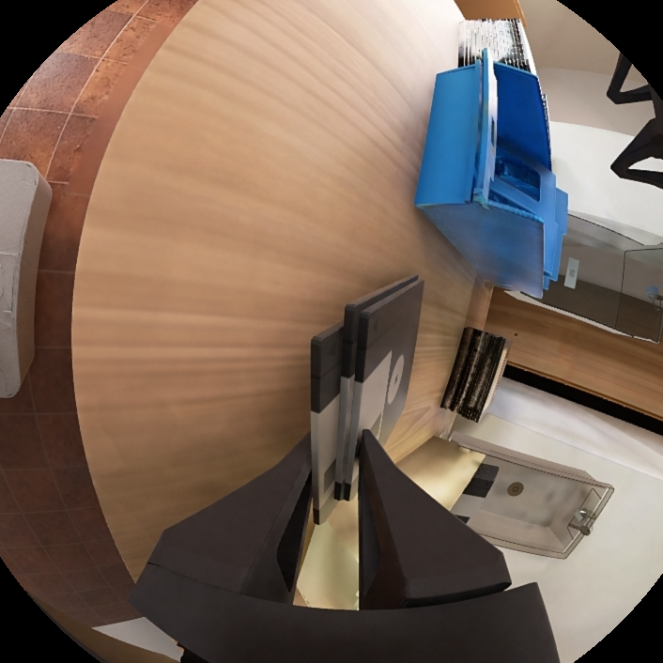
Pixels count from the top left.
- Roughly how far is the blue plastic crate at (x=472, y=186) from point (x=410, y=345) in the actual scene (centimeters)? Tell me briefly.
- It comes to 9.4 cm.
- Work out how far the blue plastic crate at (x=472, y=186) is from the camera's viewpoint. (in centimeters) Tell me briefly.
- Approximately 11.0 cm.
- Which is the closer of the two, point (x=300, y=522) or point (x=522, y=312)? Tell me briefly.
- The nearer one is point (x=300, y=522).
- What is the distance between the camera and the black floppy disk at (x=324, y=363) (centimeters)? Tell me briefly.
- Close to 7.5 cm.
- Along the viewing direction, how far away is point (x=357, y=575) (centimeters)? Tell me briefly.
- Approximately 11.7 cm.
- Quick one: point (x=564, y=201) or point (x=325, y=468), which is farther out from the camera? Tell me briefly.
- Point (x=564, y=201) is the more distant one.
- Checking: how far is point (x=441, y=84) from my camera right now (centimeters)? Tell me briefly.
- 12.2 cm.
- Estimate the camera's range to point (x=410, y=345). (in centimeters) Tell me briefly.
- Roughly 15.6 cm.
